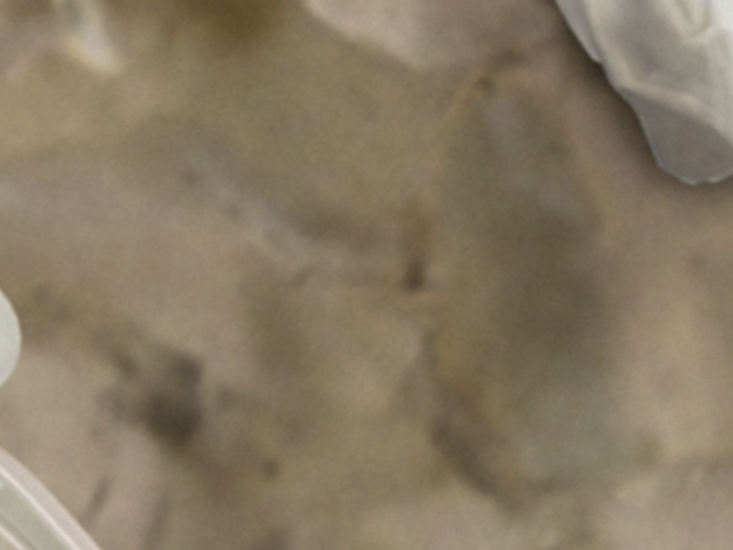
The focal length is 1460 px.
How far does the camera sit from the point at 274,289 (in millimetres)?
232

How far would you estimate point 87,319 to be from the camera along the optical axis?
0.753 feet

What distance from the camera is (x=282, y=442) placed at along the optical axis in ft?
0.771

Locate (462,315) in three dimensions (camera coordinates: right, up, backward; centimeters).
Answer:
(1.5, -0.6, -23.2)

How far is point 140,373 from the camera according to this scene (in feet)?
0.761

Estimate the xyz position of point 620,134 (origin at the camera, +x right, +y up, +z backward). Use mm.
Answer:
(39, 22, -228)

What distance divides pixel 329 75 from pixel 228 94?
0.016m

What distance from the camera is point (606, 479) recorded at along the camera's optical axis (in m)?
0.236

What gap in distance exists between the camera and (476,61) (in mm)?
229

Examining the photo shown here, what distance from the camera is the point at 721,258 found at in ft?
0.747

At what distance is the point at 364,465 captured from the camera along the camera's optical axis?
0.773 ft

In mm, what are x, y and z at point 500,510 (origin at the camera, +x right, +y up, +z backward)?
(21, -37, -237)

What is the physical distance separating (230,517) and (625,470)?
0.063 m

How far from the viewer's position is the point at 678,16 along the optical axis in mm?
208
